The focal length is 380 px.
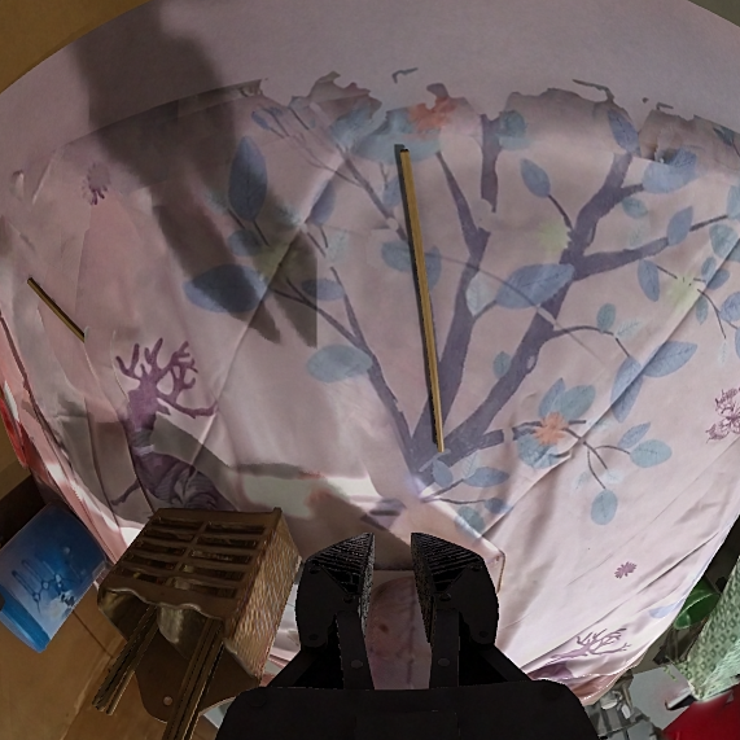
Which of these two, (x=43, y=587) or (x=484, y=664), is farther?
(x=43, y=587)

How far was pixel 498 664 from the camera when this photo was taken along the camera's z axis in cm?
8.8

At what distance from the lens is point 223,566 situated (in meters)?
0.26

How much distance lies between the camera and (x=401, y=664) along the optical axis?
24.3cm

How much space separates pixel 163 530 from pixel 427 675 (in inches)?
10.36

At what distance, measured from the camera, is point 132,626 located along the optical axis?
245 mm

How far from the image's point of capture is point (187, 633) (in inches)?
9.39

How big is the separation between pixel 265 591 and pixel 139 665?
0.14 metres

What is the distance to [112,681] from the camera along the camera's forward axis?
0.643 ft

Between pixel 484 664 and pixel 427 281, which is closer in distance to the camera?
pixel 484 664

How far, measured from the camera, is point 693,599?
3.397ft

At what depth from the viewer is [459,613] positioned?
11.3cm

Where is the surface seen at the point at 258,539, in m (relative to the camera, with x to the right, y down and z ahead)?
(-0.092, 0.138, 0.283)

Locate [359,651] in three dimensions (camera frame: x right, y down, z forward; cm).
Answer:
(-0.4, 8.5, 9.5)

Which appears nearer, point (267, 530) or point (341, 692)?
point (341, 692)

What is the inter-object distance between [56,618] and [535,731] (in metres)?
0.53

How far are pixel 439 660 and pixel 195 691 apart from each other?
9.32 inches
